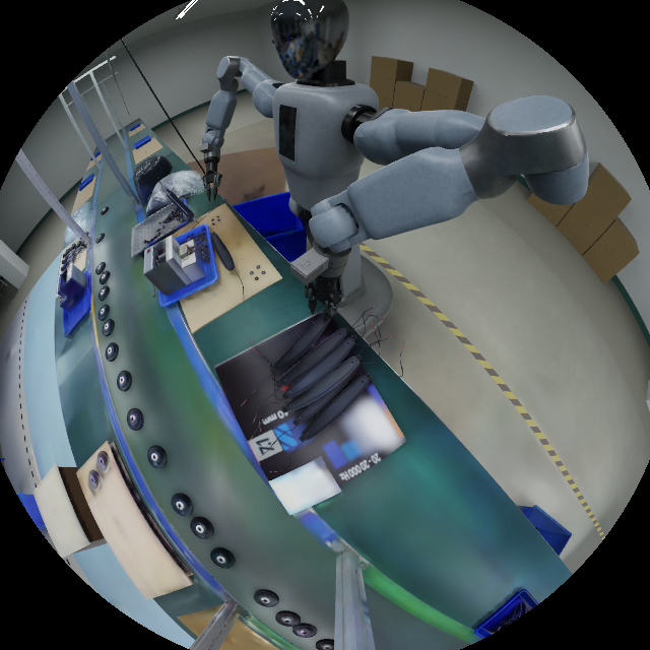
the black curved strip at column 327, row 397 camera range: 606 mm
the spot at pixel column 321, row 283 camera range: 511 mm
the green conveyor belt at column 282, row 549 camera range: 447 mm
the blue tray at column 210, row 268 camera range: 801 mm
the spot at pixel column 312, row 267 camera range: 417 mm
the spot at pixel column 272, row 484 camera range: 523 mm
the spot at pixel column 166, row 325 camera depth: 720 mm
